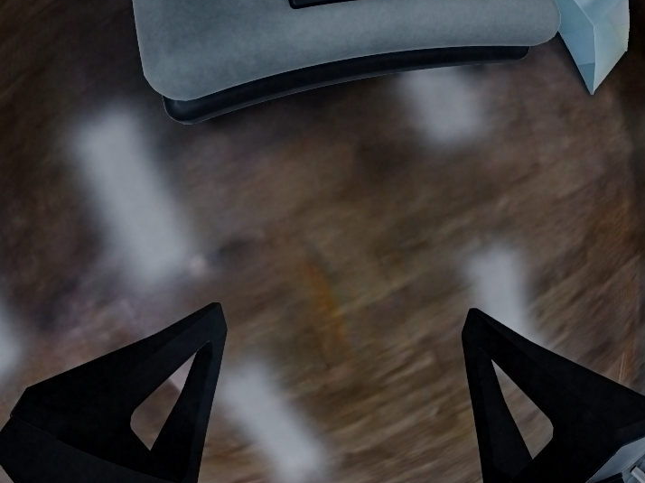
* **Up/down to aim the gripper at the spot at (x=207, y=28) (camera frame):** Up.
* **the spot at (x=207, y=28) forward distance from tips along the gripper's pointing direction:** 17.4 cm.
* **sideways and up-down TCP shift to the spot at (x=252, y=128):** 12.7 cm left, 1.8 cm up.
* **lateral gap from the fingertips to the spot at (x=207, y=28):** 11.1 cm left.
* **tool tip to the spot at (x=394, y=251) along axis:** 33.4 cm.
* **the spot at (x=394, y=251) L-R distance from jaws:** 6.7 cm right.
* **the spot at (x=252, y=128) approach depth from fingertips:** 33.9 cm.
